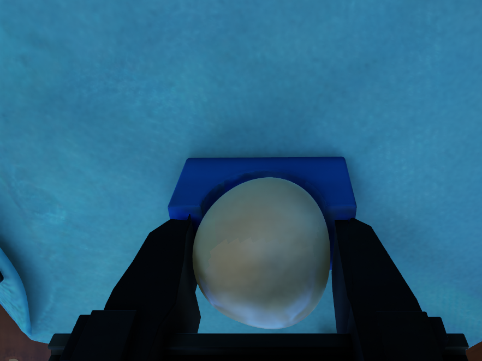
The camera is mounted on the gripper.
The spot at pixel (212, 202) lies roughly 2.1 centimetres from the fingertips.
